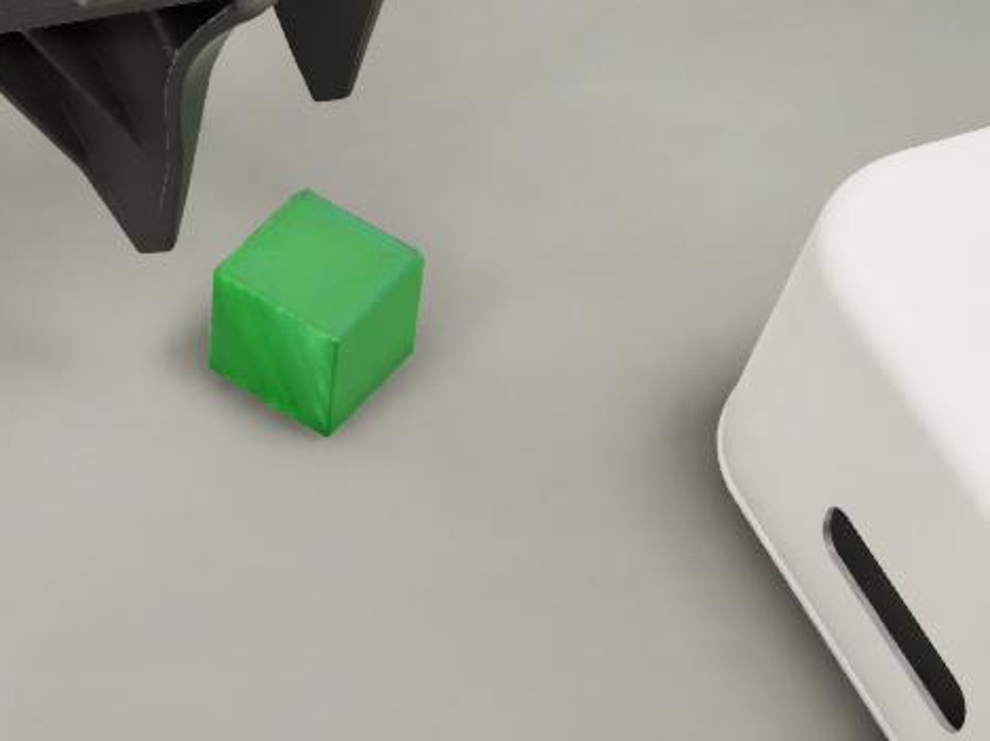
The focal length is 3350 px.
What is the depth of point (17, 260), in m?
0.91
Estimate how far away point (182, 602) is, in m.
0.83
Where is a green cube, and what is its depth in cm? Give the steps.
Pixel: (311, 262)
Edges: (261, 398), (366, 222)
Apparent size = sqrt((366 - 261)**2 + (398 - 222)**2) = 205 px
True size ~ 5.3 cm
Depth = focal length * true size / apparent size = 3350 * 5.3 / 205 = 86.6 cm
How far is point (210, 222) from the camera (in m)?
0.92
